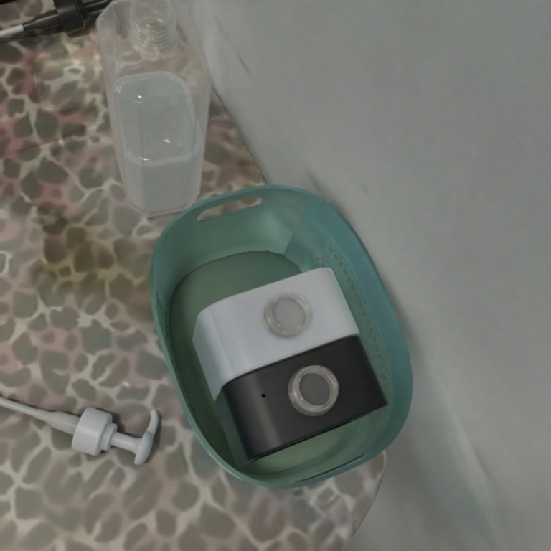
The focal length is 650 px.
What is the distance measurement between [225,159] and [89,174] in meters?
0.118

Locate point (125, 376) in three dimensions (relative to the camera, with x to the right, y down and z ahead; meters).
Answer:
(-0.116, 0.078, 0.498)

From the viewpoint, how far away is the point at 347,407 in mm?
406

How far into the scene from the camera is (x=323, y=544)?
48.0cm

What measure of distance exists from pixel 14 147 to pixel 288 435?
344mm

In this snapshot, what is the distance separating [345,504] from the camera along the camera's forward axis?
0.492m

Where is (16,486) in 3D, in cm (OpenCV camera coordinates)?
(-18.4, 15.0, 46.0)

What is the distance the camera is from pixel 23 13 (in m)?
0.592

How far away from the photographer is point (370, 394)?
1.354 feet

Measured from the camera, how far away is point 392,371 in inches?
18.06

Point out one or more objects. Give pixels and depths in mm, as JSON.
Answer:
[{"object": "white square dispenser", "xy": [236, 323], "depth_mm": 413}, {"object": "black square dispenser", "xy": [336, 399], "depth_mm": 407}]

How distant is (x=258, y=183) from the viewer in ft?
1.879

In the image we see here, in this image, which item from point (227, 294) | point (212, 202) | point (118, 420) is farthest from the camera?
point (227, 294)

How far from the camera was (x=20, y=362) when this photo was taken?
19.26 inches

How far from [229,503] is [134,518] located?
2.74 inches

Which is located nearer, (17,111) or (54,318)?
(54,318)

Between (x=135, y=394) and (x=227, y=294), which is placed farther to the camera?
(x=227, y=294)

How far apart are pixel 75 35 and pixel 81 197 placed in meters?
0.165
